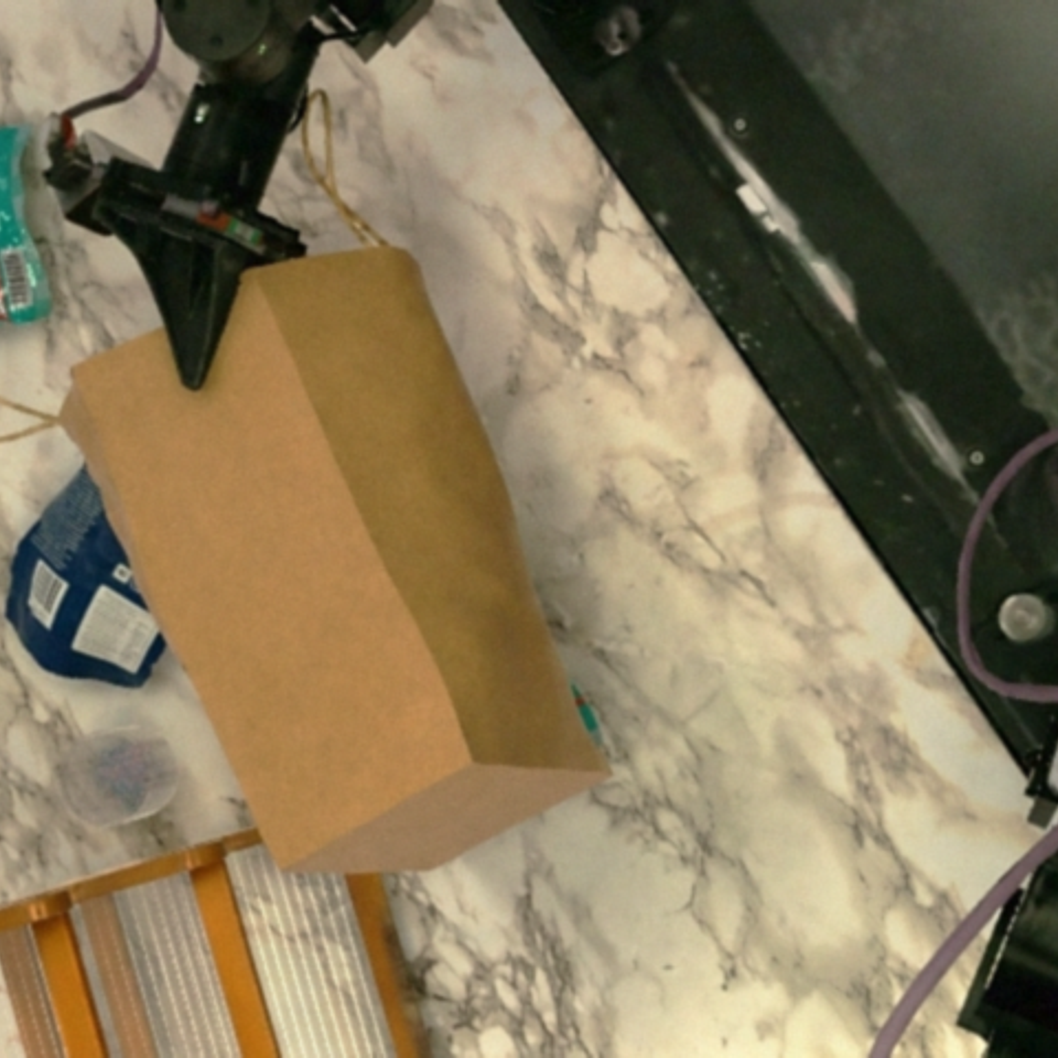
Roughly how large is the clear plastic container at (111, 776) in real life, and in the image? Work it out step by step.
Actual size: about 6.1 cm
Edges: (59, 778), (155, 778)
Apparent size = 155 - 59 = 96 px
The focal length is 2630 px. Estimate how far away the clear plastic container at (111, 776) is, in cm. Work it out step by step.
Depth = focal length * actual size / apparent size = 2630 * 6.1 / 96 = 167.1 cm
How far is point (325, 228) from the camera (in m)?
1.64
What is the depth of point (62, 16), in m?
1.67
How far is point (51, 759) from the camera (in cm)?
166.9
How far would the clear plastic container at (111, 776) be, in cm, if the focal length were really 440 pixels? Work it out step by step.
Depth = focal length * actual size / apparent size = 440 * 6.1 / 96 = 28.0 cm
